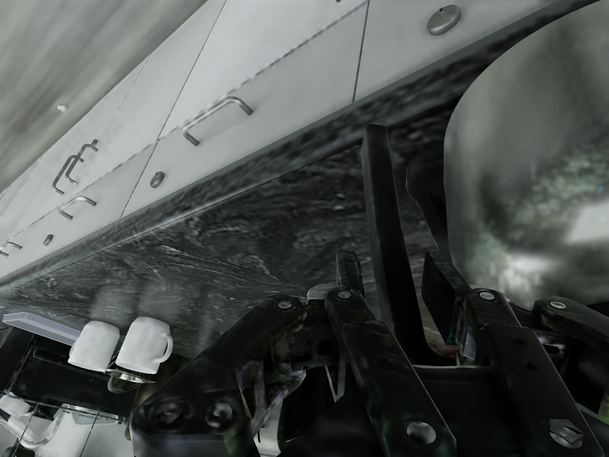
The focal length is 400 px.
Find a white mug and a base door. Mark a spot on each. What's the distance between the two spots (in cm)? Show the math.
White mug: at (86, 348), depth ≈ 83.1 cm
Base door: at (137, 115), depth ≈ 84.3 cm
Offset across the image ≈ 50.1 cm
Depth offset = 84.3 − 83.1 = 1.2 cm
Distance = √(offset across the image² + depth offset²) = √(50.1² + 1.2²) = 50.1 cm
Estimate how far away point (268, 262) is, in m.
0.48
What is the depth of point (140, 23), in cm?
122.5
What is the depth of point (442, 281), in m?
0.14
